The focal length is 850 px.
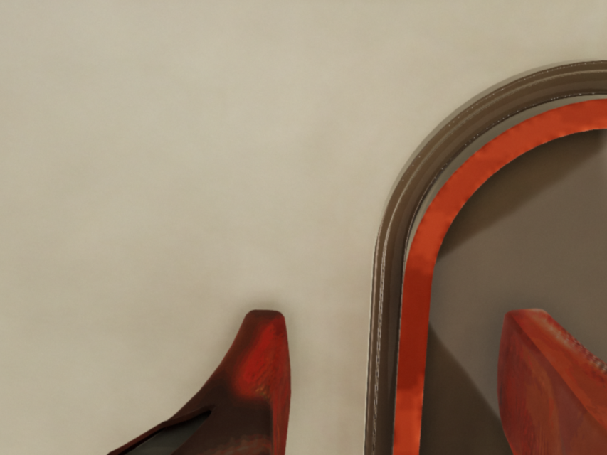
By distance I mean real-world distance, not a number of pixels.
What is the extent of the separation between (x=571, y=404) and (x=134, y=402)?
0.10 meters

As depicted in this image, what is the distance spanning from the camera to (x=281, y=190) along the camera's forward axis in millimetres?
172

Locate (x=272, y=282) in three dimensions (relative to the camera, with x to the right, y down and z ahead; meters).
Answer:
(-0.007, 0.012, 0.180)

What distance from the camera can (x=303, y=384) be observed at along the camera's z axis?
18.9 cm

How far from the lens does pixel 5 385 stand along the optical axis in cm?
18.8

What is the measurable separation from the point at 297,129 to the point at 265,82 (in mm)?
11

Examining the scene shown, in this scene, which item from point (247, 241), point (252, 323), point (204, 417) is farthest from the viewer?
point (247, 241)

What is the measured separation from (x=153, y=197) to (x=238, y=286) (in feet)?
0.09

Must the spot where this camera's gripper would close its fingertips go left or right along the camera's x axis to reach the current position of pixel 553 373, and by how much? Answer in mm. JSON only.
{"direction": "right", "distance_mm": 23}

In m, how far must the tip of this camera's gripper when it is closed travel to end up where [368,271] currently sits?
0.02

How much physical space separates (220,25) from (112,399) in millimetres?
86

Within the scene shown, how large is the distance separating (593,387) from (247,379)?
0.174ft

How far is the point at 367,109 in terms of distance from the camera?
166 mm

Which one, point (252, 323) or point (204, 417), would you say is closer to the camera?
point (204, 417)

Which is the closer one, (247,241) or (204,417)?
(204,417)

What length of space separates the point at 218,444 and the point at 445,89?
86 mm

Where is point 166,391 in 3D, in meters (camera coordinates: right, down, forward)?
(-0.030, 0.036, 0.189)

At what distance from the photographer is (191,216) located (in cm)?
17.4

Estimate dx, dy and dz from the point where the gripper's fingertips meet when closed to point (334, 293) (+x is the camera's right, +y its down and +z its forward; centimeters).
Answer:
(-1.1, -1.2, 1.1)

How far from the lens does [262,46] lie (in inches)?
6.36

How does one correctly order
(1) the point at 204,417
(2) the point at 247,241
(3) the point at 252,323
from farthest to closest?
(2) the point at 247,241, (3) the point at 252,323, (1) the point at 204,417

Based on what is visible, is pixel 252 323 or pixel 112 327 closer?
pixel 252 323

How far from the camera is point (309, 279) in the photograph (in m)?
0.18

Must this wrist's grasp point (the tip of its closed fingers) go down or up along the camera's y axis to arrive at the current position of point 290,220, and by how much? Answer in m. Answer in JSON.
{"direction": "up", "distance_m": 0.028}

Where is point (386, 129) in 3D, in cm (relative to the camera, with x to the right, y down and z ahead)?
(1.6, -1.9, 16.8)

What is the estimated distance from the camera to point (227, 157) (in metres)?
0.17

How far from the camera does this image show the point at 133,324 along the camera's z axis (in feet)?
0.60
